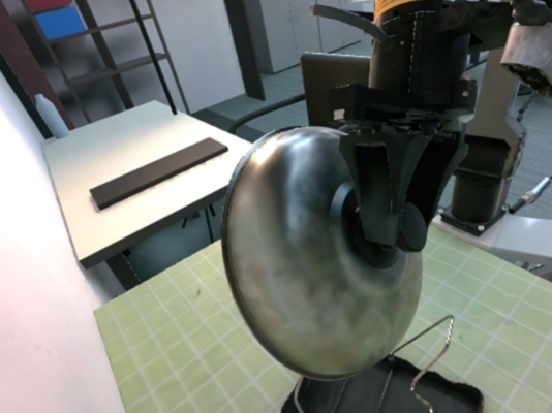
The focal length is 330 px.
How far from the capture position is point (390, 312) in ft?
0.81

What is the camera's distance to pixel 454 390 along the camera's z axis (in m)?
0.39

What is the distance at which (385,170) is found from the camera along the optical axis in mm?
216

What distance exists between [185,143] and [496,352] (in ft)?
3.69

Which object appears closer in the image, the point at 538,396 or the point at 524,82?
the point at 524,82

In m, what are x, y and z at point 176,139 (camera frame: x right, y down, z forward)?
(-0.386, -0.256, 1.299)

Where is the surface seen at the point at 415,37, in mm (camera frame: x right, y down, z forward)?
(81, -99, 198)

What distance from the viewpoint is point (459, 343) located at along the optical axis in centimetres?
44.0

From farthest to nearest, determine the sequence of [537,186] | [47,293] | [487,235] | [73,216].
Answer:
[73,216] → [537,186] → [487,235] → [47,293]

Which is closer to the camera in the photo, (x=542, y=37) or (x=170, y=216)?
(x=542, y=37)

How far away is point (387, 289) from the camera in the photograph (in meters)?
0.24

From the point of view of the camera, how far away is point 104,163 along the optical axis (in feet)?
4.07

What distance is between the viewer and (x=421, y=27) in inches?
7.81

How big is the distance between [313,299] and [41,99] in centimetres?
179.2

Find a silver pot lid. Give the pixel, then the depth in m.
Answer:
[281, 207], 0.216 m

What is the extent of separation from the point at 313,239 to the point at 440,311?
14.64 inches

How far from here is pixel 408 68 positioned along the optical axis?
8.09 inches

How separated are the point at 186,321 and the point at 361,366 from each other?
0.40 meters
